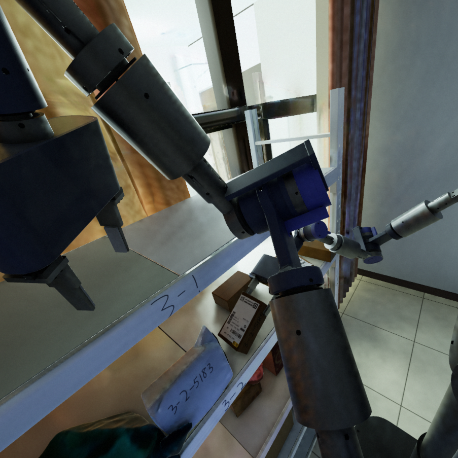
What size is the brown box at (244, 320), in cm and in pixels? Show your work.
Actual size ~ 14.7 cm
Edges: (230, 346), (257, 299)
Size in the image = sqrt((257 - 230)**2 + (346 - 299)**2) = 54 px
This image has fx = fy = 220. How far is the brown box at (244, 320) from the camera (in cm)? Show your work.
Distance from the camera = focal length * actual size / size in the image = 220 * 14.7 / 54 = 59.9 cm
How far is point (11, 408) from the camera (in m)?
0.235
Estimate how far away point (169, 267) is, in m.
0.409
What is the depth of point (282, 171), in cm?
26.4
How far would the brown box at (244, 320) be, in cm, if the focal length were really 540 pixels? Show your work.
Distance from the camera = focal length * actual size / size in the image = 540 * 14.7 / 54 = 147.0 cm
